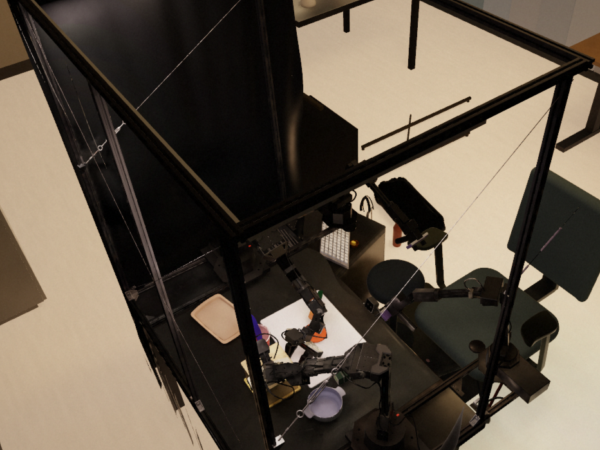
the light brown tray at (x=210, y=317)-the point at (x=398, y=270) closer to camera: the light brown tray at (x=210, y=317)
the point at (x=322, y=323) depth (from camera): 2.2 m
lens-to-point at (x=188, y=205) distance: 2.5 m
